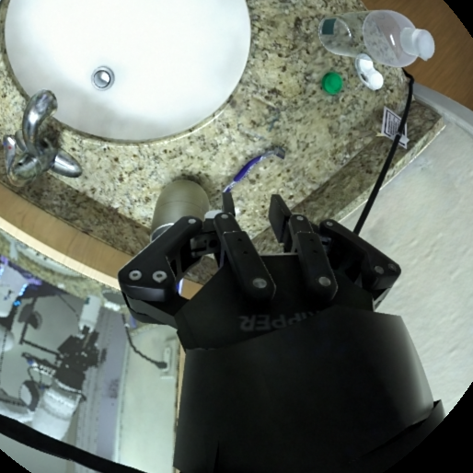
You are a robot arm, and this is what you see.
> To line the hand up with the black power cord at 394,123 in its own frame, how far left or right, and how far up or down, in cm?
Right: 24.6 cm, up: 8.5 cm.
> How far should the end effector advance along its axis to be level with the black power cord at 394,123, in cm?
Roughly 11.6 cm.
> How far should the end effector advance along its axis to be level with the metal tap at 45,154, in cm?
Roughly 12.1 cm.
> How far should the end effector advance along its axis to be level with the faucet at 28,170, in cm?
Roughly 7.6 cm.
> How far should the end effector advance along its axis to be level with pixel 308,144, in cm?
Roughly 17.0 cm.
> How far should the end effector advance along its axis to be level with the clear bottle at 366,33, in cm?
Roughly 2.1 cm.
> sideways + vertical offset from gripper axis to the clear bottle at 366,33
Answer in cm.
Right: 10.7 cm, up: 16.1 cm.
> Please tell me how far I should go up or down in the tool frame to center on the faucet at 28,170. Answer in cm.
Up: 1.4 cm.
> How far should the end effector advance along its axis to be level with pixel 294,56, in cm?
Roughly 13.6 cm.
